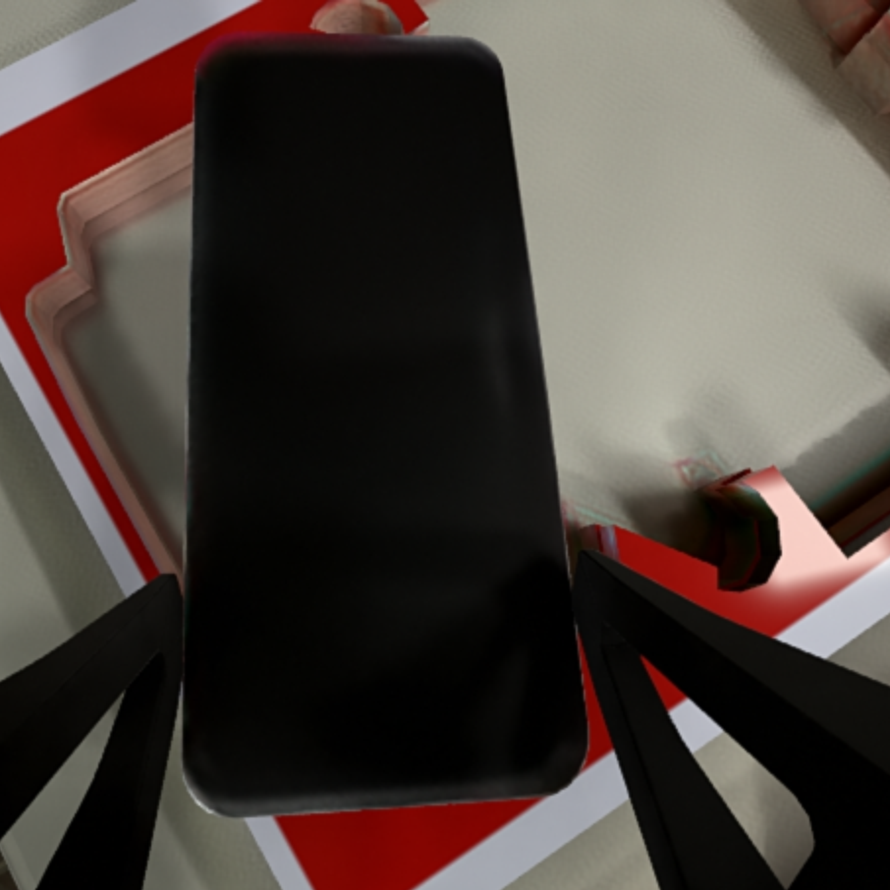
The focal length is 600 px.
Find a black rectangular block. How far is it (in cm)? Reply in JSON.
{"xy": [409, 684], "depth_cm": 11.7}
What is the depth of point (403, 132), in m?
0.14
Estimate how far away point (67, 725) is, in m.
0.07
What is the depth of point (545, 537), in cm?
12.4
